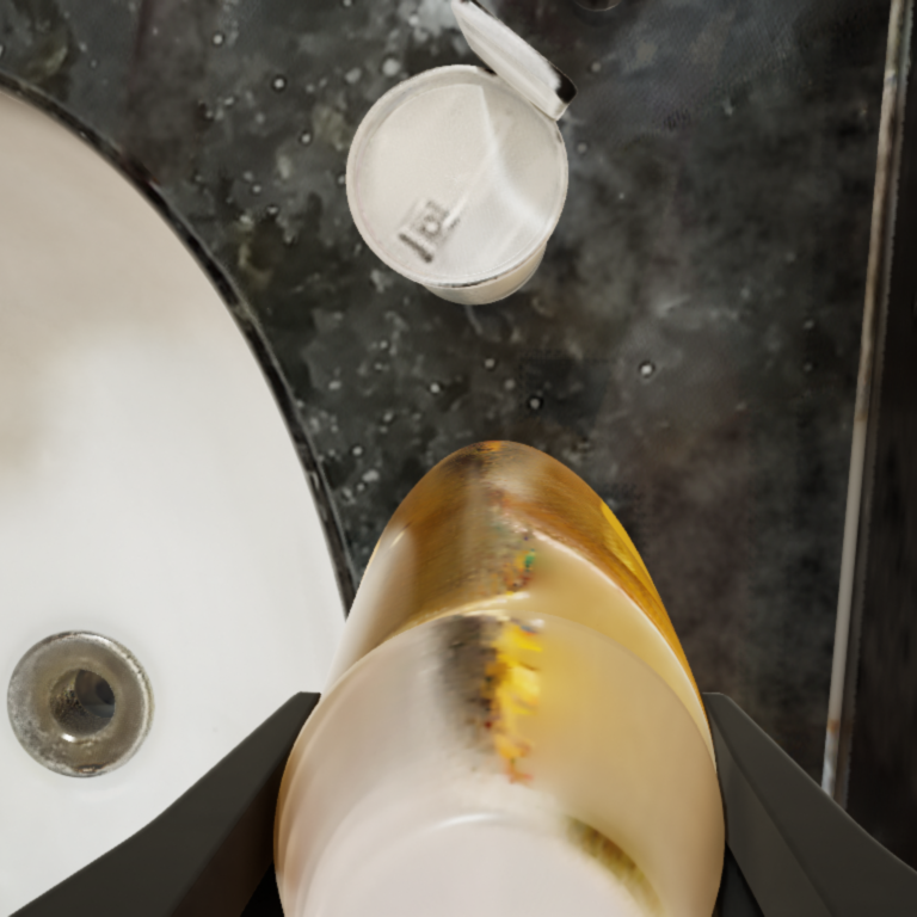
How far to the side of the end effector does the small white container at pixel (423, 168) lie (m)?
Left by 0.016 metres
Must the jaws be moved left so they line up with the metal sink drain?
Yes
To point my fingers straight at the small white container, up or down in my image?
Up
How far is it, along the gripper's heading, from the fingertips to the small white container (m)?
Around 0.077 metres
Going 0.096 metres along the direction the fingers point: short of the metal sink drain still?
Yes
